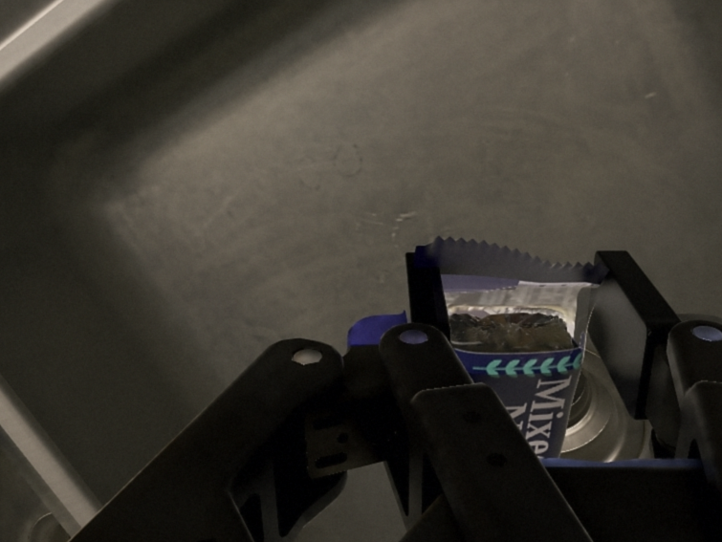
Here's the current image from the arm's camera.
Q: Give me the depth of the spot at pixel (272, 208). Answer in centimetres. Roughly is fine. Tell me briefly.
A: Around 40 cm.
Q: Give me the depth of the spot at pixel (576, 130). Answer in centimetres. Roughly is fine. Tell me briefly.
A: Around 35 cm.
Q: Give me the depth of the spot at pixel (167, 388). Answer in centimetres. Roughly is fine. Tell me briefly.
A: Around 43 cm.
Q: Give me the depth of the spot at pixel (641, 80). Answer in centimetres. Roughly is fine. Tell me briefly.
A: Around 33 cm.
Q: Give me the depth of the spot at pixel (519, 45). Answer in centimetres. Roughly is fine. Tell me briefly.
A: Around 34 cm.
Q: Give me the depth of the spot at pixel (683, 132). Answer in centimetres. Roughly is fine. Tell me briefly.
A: Around 33 cm.
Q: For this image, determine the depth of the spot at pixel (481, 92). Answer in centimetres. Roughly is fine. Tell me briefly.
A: Approximately 35 cm.
